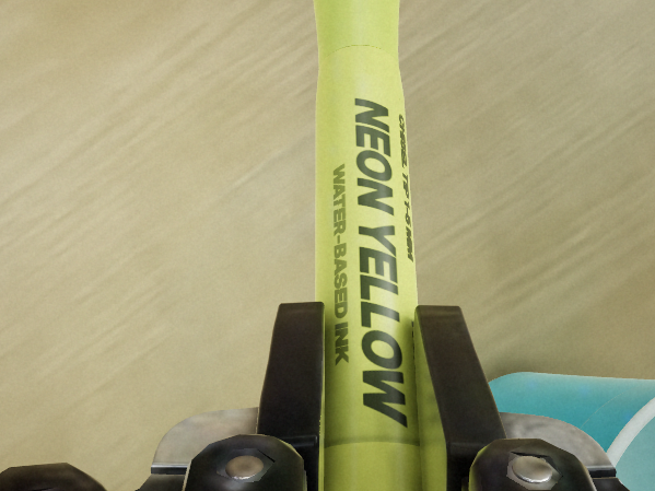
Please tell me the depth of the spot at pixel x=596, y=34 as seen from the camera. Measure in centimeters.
31.9 centimeters

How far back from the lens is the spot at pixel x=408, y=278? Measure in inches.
4.9 inches

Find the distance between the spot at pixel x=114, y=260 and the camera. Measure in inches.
10.6 inches

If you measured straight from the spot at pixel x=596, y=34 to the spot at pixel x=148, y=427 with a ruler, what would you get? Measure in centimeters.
23.5 centimeters

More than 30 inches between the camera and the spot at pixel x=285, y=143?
no

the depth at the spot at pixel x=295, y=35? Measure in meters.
0.288 meters

